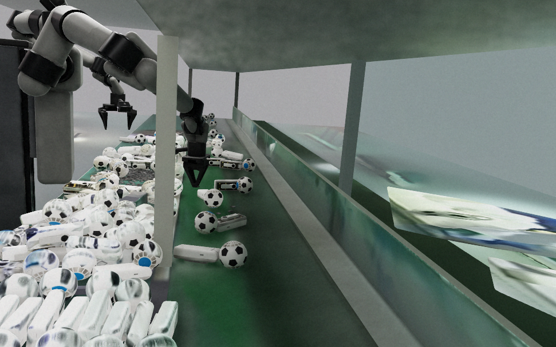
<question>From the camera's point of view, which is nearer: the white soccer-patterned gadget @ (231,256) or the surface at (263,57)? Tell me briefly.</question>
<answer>The closer one is the white soccer-patterned gadget @ (231,256).</answer>
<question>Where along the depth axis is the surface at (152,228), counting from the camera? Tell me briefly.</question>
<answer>1061 millimetres, roughly.</answer>
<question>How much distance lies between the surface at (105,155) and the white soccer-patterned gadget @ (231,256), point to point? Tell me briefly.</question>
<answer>Around 1297 millimetres.</answer>
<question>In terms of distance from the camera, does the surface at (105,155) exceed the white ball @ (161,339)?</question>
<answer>Yes</answer>
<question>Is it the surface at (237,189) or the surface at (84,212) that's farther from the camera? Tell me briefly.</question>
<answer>Looks like the surface at (237,189).</answer>
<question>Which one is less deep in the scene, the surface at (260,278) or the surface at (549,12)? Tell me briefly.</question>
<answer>It looks like the surface at (549,12) is nearer.</answer>
